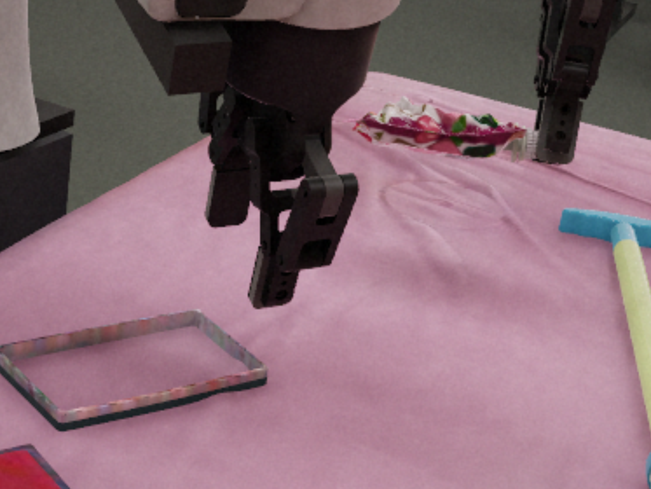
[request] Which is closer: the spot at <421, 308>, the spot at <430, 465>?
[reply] the spot at <430, 465>
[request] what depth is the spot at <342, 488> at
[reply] 703 millimetres
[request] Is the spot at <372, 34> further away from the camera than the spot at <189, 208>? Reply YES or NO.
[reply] NO
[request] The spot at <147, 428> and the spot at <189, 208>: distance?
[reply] 298 millimetres
